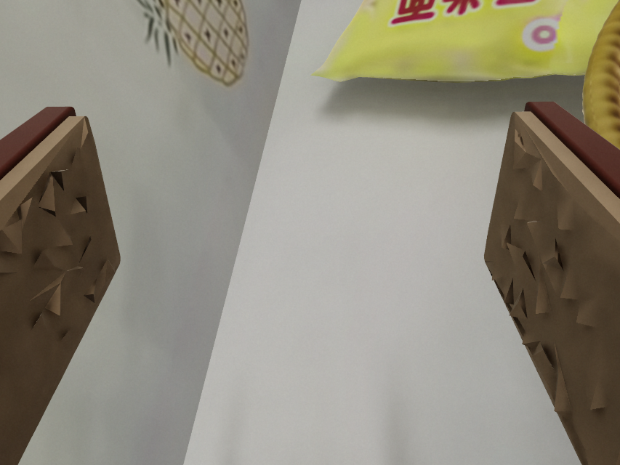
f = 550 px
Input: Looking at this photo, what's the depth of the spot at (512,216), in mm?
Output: 67mm
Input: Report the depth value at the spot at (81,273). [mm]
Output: 65mm
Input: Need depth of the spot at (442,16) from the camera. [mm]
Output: 260mm
